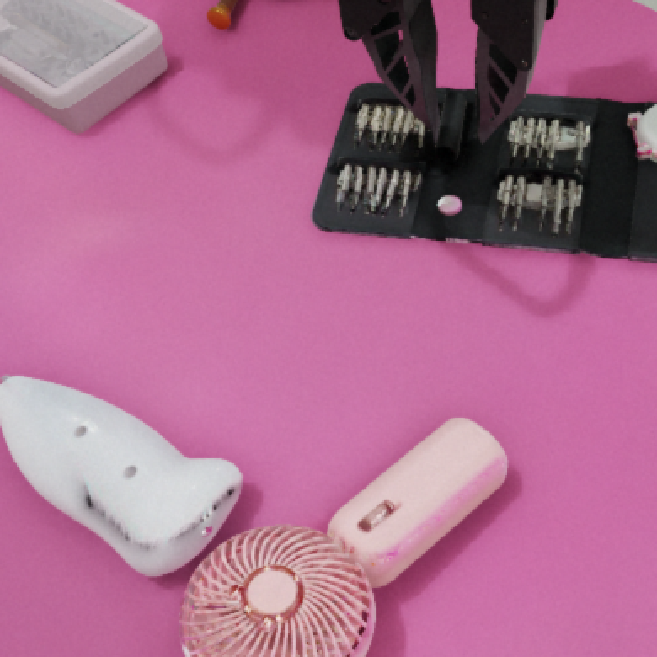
Operator: Tell me the distance between the pink handheld fan near x=268, y=587 and the plastic box near x=12, y=16. (in mm)
Robot: 387 millimeters
Operator: Tell me the distance between the white handheld frother near x=95, y=440 and pixel x=118, y=480. (in mm)
Robot: 23 millimeters
Operator: Tell me the distance between pixel x=5, y=135 and pixel x=359, y=474. (in mm)
Robot: 295 millimeters
Operator: Tell me the distance between pixel x=165, y=583 and pixel x=371, y=452. (in mm)
Robot: 99 millimeters
Operator: Tell me the distance between pixel x=561, y=214 and pixel x=64, y=482. (in mm)
Robot: 259 millimeters
Operator: quick q: the plastic box near x=12, y=16 under 1100 millimeters from the cam?
Robot: Yep
Operator: is the pink handheld fan near x=268, y=587 behind pixel x=5, y=135 depth-wise
Robot: Nope
